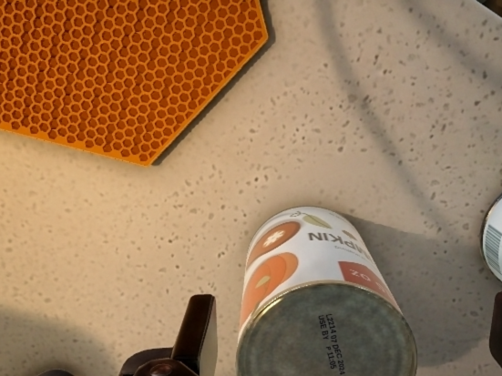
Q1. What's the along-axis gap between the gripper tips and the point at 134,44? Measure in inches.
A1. 5.1

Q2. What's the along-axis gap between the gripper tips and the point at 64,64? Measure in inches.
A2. 5.2

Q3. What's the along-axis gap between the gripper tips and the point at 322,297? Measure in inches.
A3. 1.1

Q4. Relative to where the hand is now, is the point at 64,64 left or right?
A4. left

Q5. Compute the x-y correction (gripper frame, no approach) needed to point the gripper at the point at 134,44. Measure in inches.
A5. left: 3.8 and up: 3.4

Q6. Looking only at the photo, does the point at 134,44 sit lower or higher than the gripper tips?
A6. higher

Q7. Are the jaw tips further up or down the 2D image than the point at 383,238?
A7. down

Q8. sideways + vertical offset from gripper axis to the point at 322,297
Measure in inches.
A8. left: 0.2 and down: 0.5

